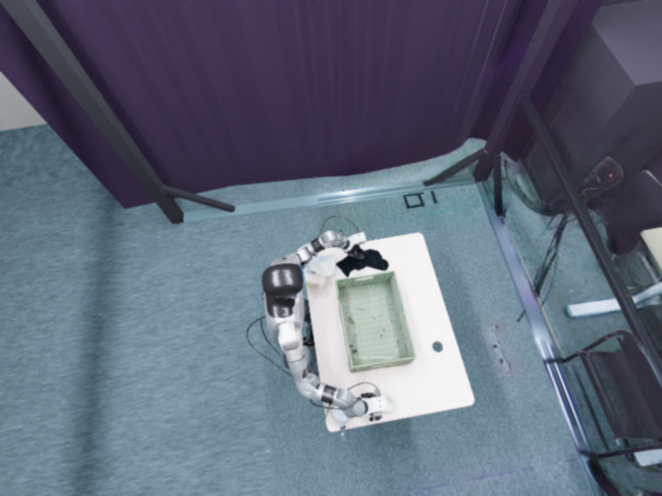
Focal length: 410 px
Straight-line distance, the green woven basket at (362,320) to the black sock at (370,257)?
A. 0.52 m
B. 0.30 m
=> B
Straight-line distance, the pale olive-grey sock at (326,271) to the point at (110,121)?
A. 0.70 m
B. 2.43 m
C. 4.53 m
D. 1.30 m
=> D
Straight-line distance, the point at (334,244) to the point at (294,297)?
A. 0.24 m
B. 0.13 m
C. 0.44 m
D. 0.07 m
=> C
